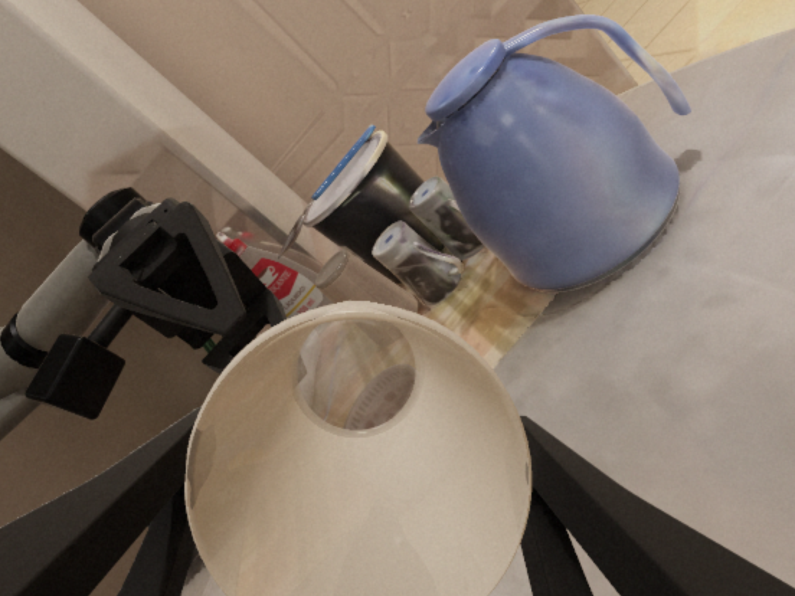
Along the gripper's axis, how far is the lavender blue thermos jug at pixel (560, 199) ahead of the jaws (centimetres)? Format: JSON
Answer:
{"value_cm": 22.2}
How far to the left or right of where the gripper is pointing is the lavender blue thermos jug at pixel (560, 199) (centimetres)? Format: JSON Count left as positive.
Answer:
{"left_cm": -12.8}
